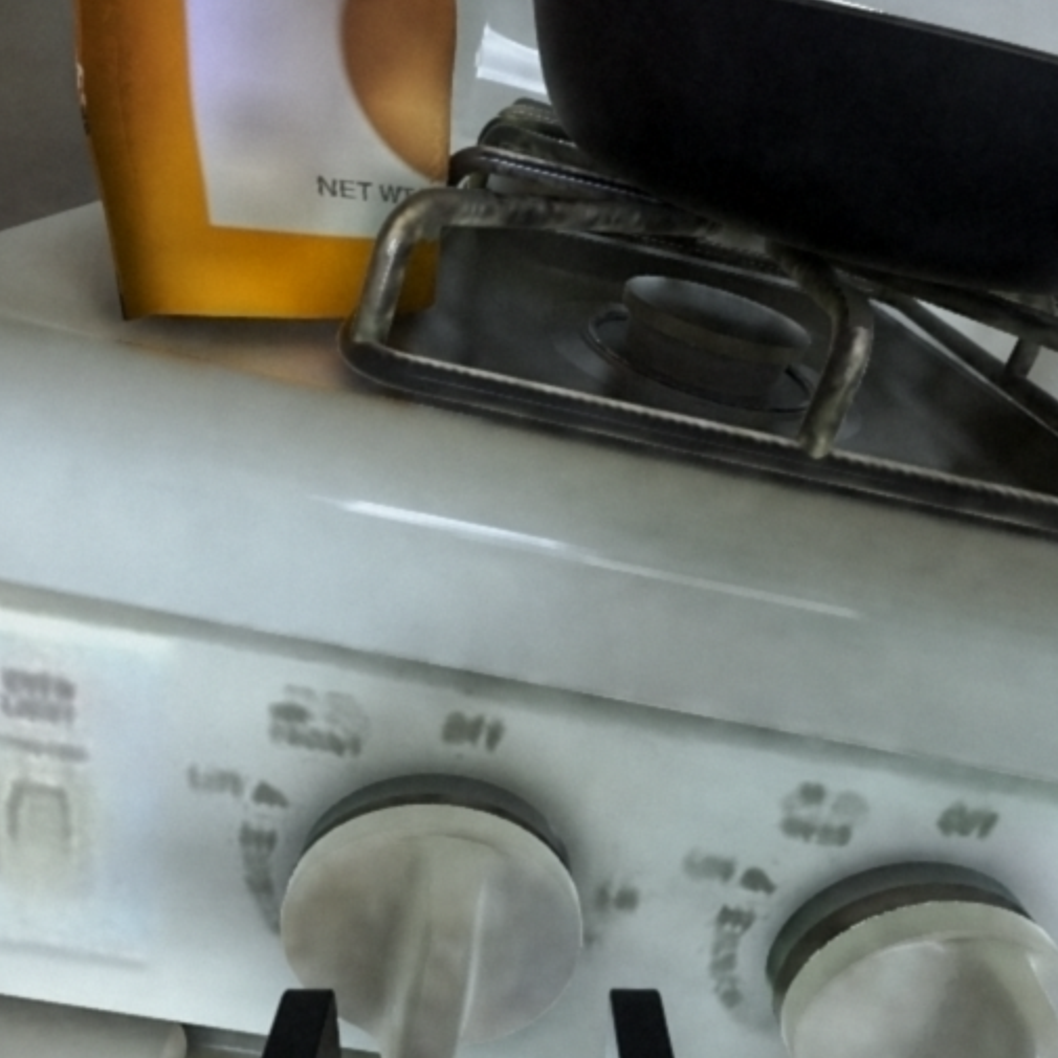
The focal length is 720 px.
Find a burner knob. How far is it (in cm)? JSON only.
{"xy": [392, 870], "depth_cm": 11.2}
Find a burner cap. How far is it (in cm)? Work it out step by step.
Location: (736, 317)
Edges: (624, 290), (806, 350)
Span in the image = sqrt((806 - 624)**2 + (350 - 290)**2) = 192 px
True span ~ 6.1 cm
Depth = focal length * true span / span in the image = 720 * 6.1 / 192 = 22.9 cm
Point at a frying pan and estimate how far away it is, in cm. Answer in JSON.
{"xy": [1004, 185], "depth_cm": 14.0}
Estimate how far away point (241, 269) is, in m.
0.154
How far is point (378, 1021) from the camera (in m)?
0.120
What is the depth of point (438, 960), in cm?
9.9
